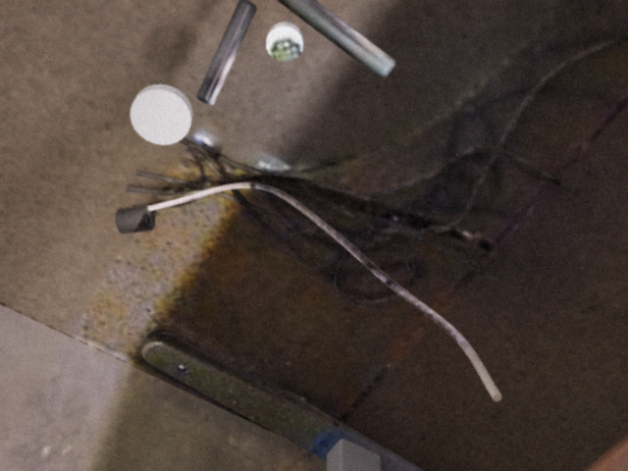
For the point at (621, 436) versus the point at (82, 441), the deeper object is the point at (621, 436).
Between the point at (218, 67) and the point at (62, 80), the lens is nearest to the point at (218, 67).
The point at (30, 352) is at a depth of 1.3m.
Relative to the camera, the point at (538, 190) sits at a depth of 1.2m.
